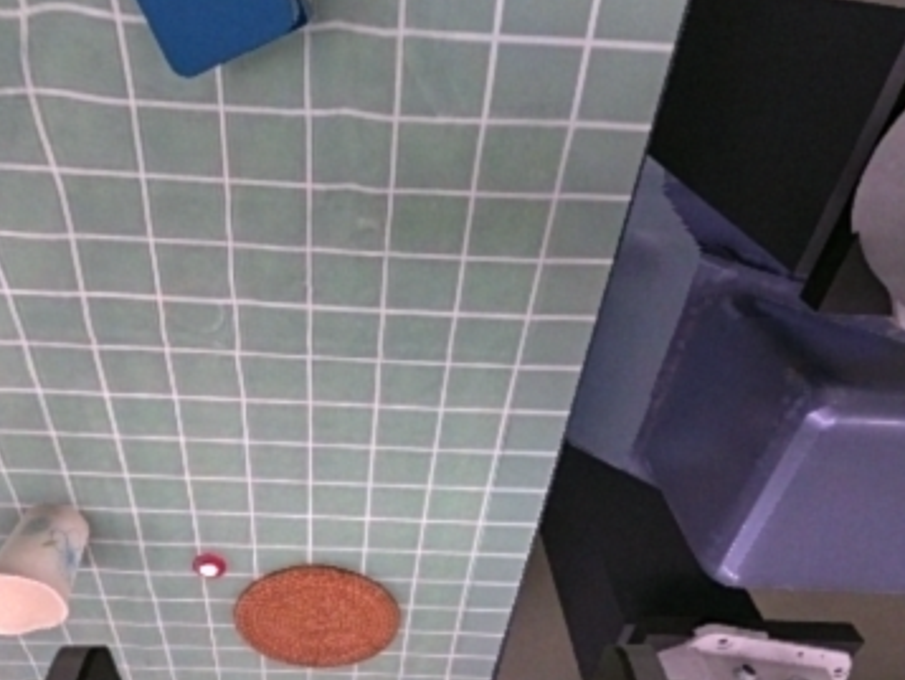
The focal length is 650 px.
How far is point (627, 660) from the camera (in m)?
0.105
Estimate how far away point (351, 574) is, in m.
0.570
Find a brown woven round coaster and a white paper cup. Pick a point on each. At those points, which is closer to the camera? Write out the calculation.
Brown woven round coaster: pixel (335, 630), depth ≈ 61.7 cm
White paper cup: pixel (31, 556), depth ≈ 47.5 cm
Comparison: 47.5 < 61.7
Closer: white paper cup
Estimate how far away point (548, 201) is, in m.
0.376
